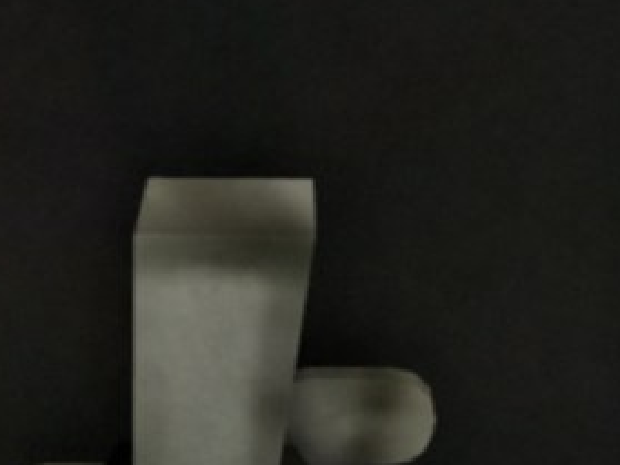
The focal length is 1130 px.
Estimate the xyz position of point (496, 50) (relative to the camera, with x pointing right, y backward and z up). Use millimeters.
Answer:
(13, -83, 13)

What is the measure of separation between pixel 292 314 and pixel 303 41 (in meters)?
0.03

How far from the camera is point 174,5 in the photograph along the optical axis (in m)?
0.08

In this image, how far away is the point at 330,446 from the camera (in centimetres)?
7.9

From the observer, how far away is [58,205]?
3.62 inches

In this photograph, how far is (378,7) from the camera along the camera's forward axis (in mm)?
83

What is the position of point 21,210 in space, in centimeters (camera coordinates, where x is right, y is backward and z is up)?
(-2.4, -9.2, 0.2)

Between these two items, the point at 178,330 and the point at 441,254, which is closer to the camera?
the point at 178,330

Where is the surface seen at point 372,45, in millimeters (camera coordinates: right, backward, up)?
(4, -84, 14)

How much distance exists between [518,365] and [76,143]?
0.131 ft

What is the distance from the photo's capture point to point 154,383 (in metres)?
0.07

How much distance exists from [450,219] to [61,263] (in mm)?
32

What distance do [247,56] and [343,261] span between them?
18 mm

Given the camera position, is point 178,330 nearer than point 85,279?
Yes

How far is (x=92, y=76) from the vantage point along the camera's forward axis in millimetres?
87

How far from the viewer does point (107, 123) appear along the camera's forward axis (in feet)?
0.29

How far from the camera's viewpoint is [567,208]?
8.8cm

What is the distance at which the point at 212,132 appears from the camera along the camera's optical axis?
0.09m

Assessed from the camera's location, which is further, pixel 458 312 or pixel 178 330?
pixel 458 312
